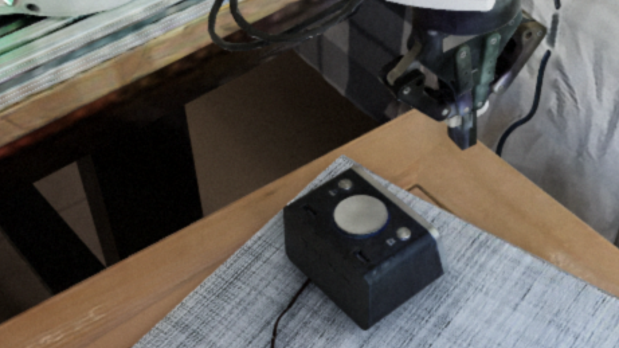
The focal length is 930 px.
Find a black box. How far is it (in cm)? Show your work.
Position in the image: (376, 257)
Opposite edges: (307, 192), (415, 295)
Apparent size = √((415 - 307)² + (295 - 192)²) = 149 px
Physical size ≈ 11.1 cm
Distance = focal length · physical size / apparent size = 930 · 11.1 / 149 = 69.3 cm
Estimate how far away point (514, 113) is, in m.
1.062
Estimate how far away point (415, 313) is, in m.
0.693
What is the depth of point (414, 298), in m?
0.704
